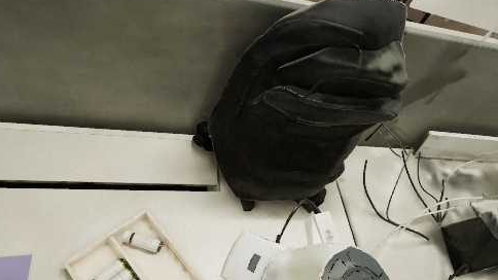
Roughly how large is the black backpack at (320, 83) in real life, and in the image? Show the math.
Physical size ≈ 52.4 cm
Edges: (230, 188), (392, 0)
Apparent size = sqrt((392 - 230)^2 + (188 - 0)^2) = 248 px
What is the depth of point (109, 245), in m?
0.679
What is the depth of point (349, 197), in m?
0.924
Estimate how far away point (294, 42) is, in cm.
57.4
